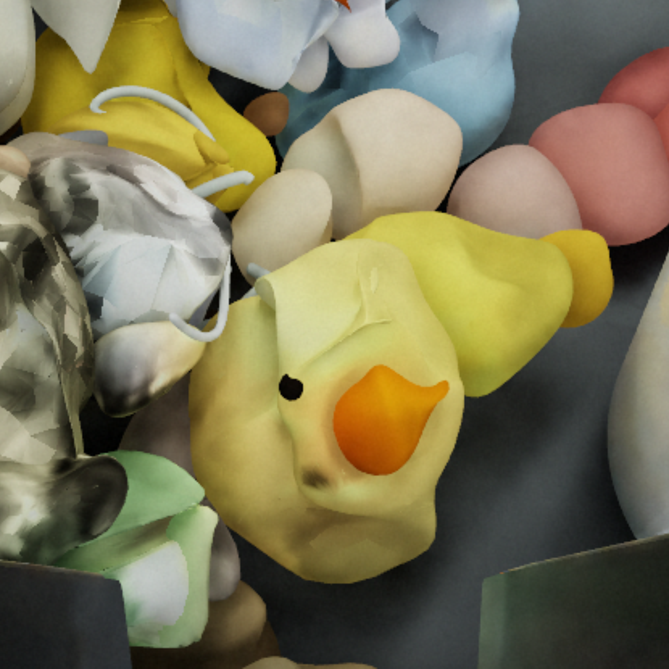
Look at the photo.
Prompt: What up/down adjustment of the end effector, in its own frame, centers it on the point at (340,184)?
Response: 2.2cm down

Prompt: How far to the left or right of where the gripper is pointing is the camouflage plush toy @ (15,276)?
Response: 4.2cm left

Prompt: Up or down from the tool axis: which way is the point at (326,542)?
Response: Down

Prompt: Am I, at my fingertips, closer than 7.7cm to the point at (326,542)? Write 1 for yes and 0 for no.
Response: 0

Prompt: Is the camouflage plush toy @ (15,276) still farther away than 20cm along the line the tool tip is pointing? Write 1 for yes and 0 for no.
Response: 0

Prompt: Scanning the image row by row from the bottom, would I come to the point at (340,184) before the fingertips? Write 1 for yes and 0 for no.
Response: 0

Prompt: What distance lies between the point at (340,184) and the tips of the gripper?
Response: About 13.9cm

